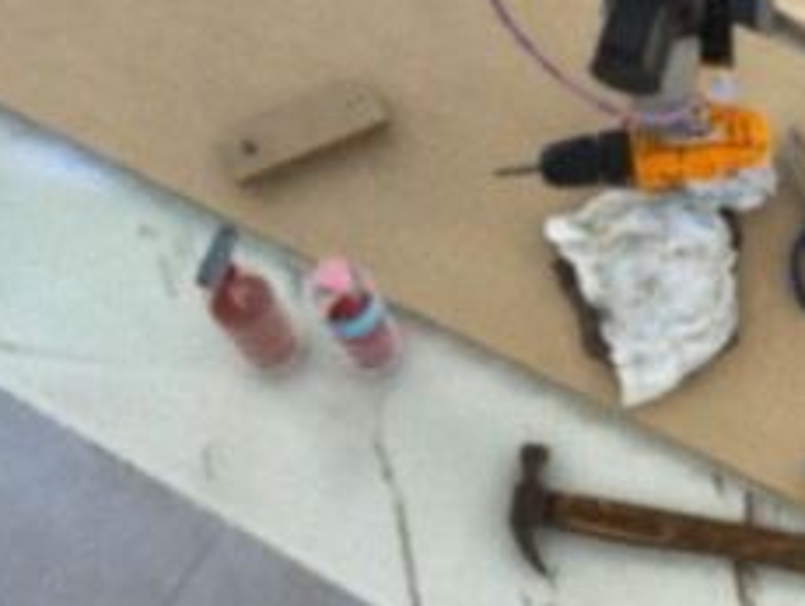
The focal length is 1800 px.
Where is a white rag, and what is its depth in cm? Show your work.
Location: (673, 292)
Edge pixels: (620, 189), (701, 367)
Apparent size = √((701 - 620)² + (367 - 189)²) = 196 px
True size ≈ 17.8 cm
Depth = focal length × true size / apparent size = 1800 × 17.8 / 196 = 163.5 cm
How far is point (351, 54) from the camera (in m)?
1.728
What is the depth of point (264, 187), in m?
1.672
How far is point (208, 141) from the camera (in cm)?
169.5
